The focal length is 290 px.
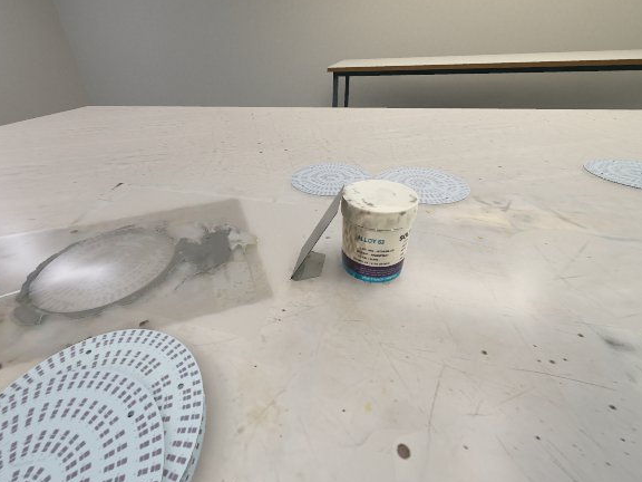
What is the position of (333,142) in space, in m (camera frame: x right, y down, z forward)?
(0.023, -0.215, 0.619)

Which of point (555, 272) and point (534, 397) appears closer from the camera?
point (534, 397)

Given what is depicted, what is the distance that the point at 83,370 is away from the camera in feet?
0.563

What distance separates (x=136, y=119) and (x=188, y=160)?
0.500 metres

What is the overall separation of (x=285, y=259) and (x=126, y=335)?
0.148m

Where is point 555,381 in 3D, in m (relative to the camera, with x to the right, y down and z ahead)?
(0.143, 0.085, 0.206)

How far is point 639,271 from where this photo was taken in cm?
29.3

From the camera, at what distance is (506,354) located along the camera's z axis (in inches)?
8.63

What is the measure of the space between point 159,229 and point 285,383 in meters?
0.243

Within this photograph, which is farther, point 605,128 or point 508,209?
point 605,128

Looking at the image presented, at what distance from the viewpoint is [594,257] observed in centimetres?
30.9

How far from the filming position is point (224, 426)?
17.2 centimetres

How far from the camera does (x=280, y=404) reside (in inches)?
7.24

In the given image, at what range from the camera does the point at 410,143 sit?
0.606 m

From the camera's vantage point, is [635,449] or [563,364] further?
[563,364]

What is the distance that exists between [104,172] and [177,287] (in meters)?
0.389

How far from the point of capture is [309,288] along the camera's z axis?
26.4 centimetres
